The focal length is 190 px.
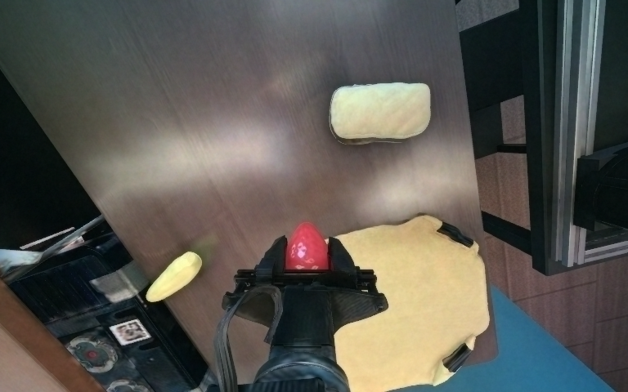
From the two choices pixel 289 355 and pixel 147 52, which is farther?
pixel 147 52

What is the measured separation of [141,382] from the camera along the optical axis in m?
0.283

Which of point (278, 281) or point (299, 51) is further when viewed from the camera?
point (299, 51)

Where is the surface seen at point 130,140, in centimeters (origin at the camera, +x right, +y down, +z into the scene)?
(-20.8, -6.3, 21.3)

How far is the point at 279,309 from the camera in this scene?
0.083 meters

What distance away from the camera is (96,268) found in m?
0.239

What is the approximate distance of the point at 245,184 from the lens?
0.225m

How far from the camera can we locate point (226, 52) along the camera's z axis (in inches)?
7.42

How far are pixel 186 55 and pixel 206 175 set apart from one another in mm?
122

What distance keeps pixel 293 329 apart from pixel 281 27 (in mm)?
245

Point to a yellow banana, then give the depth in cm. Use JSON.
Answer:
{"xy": [172, 275], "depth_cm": 22.1}

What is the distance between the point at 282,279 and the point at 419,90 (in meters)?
0.189

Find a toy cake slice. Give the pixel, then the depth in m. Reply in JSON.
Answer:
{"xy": [378, 110], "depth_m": 0.163}

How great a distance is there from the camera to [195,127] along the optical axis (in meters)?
0.208

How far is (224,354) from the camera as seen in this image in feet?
0.219

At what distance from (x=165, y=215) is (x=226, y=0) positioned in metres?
0.241

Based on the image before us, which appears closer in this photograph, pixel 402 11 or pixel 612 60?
pixel 402 11

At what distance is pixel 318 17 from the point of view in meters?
0.179

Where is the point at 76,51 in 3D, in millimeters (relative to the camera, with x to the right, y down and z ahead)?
(-240, -146, 190)
